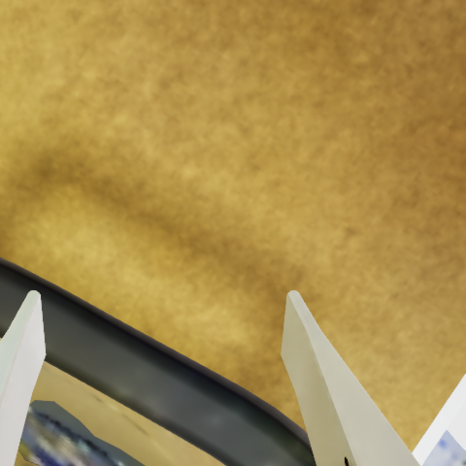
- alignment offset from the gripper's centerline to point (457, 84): 7.4 inches right, then 0.6 inches down.
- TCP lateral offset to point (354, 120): 4.9 inches right.
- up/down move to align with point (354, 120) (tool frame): 1.5 inches down.
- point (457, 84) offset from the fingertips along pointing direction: 11.2 inches.
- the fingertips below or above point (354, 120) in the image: Below.
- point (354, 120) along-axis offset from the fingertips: 11.0 inches.
